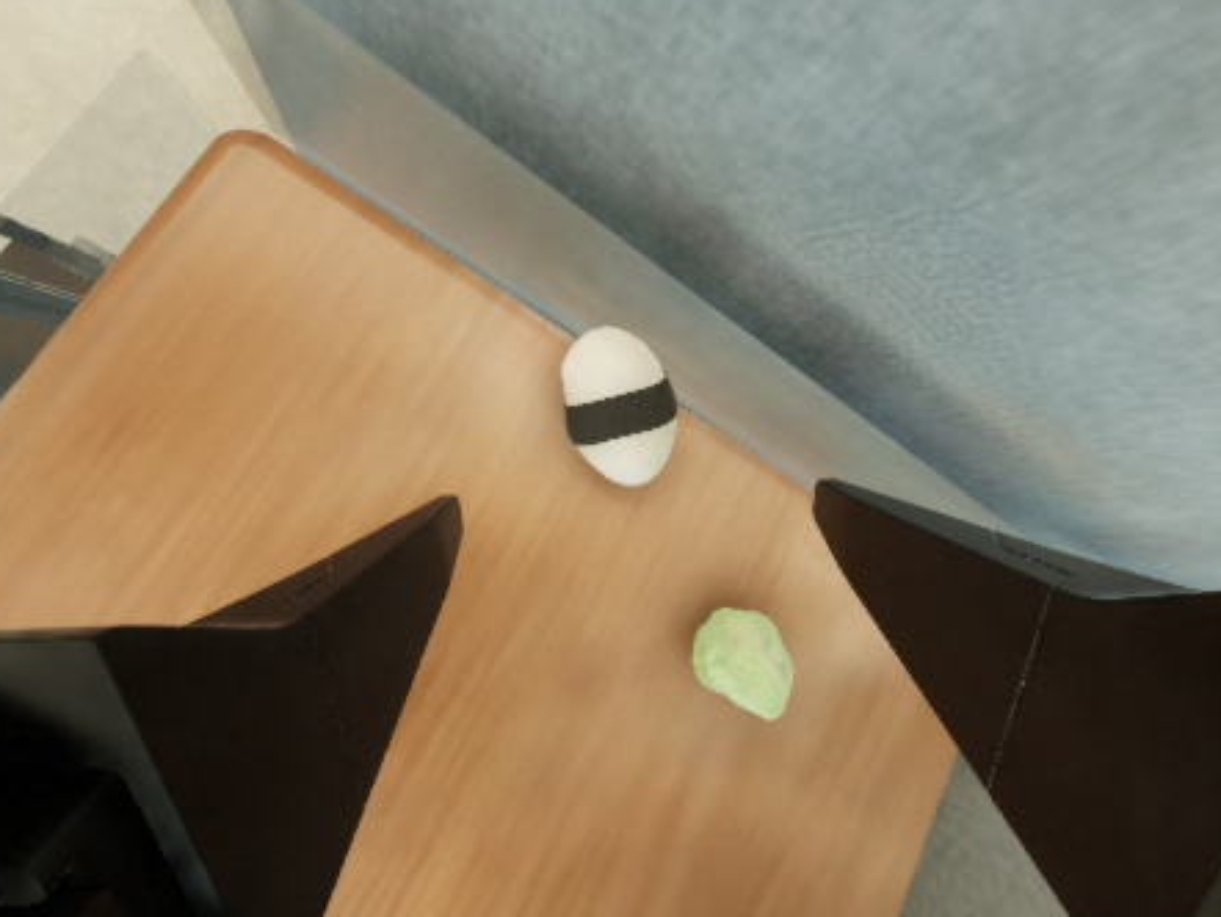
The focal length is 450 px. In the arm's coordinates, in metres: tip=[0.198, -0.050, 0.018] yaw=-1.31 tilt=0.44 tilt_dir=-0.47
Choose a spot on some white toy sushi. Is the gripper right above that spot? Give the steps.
White toy sushi: at (609, 399)
Going straight down, the gripper lands at: (573, 477)
Gap right in the picture ≈ 0.002 m
Gap up in the picture ≈ 0.028 m
Picture right, in the arm's axes = (cos(yaw), sin(yaw)) = (cos(-1.31), sin(-1.31)) = (0.258, -0.966)
Picture up, in the arm's axes = (-sin(yaw), cos(yaw)) = (0.966, 0.258)
Move = gap right × picture right + gap up × picture up = 0.002 × (0.258, -0.966) + 0.028 × (0.966, 0.258) = (0.028, 0.005) m
Target = tip + move = (0.198, -0.050) + (0.028, 0.005) = (0.226, -0.045) m
Distance to move = √(0.028² + 0.005²) = 0.028 m
Lined up (within 0.02 m)? 0.028 ≥ 0.02, so no
